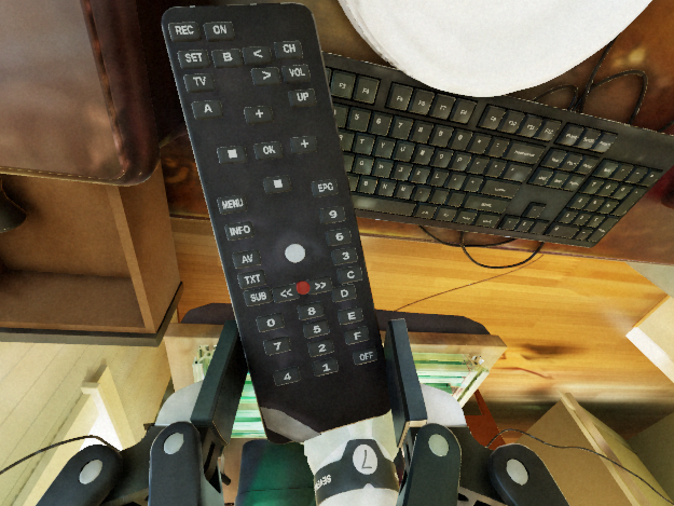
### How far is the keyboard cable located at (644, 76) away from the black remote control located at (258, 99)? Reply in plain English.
The 3D distance between the keyboard cable located at (644, 76) and the black remote control located at (258, 99) comes to 14.5 inches.

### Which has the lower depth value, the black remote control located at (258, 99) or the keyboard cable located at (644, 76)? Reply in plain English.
Between the black remote control located at (258, 99) and the keyboard cable located at (644, 76), the lens is nearest to the black remote control.

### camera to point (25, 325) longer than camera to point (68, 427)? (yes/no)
no

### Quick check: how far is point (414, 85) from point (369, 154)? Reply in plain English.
Straight-line distance, point (414, 85) to point (369, 154): 2.6 inches.

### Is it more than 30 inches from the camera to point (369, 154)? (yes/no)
no

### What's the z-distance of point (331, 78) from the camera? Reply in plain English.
In this image, the depth of point (331, 78) is roughly 9.2 inches.

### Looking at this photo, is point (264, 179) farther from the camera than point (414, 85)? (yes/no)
no

